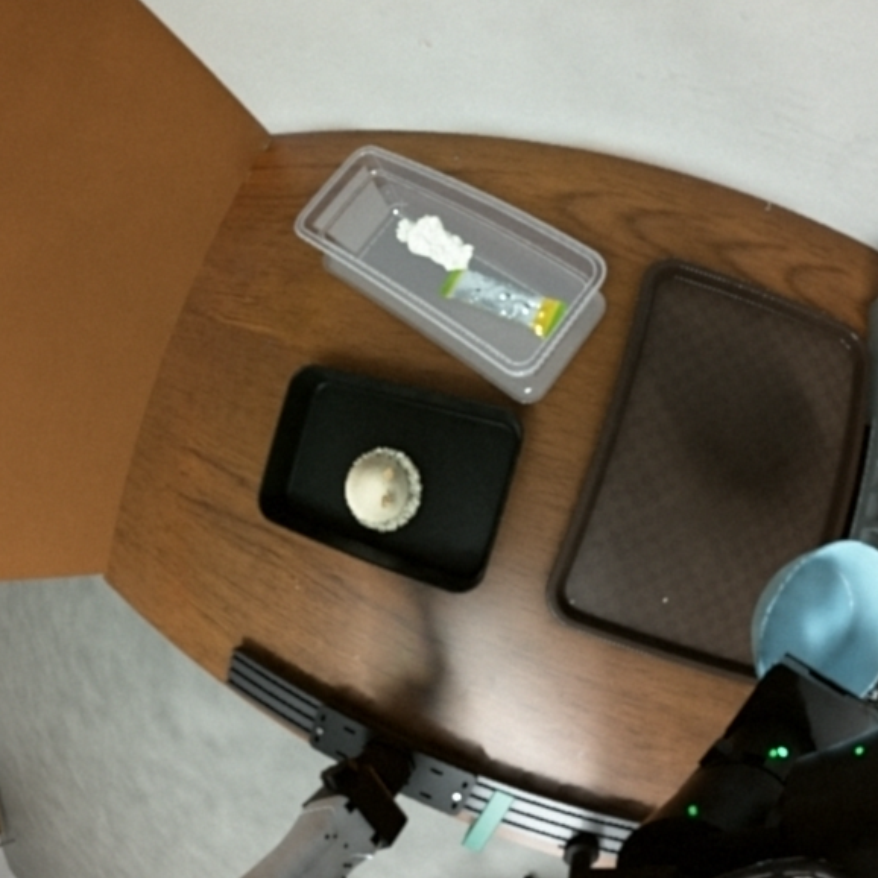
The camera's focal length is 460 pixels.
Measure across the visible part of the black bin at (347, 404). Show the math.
Actual size: about 19.1 cm
Opposite edges: (363, 562), (413, 386)
Apparent size = sqrt((413 - 363)^2 + (562 - 386)^2) = 183 px
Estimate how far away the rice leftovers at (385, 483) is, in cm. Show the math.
Actual size: about 8.6 cm
Opposite edges: (370, 525), (397, 452)
Apparent size = sqrt((397 - 370)^2 + (525 - 452)^2) = 78 px
Depth = focal length * actual size / apparent size = 460 * 8.6 / 78 = 50.7 cm
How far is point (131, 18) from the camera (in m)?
0.34
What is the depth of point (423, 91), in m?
0.49
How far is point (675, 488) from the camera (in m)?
0.42
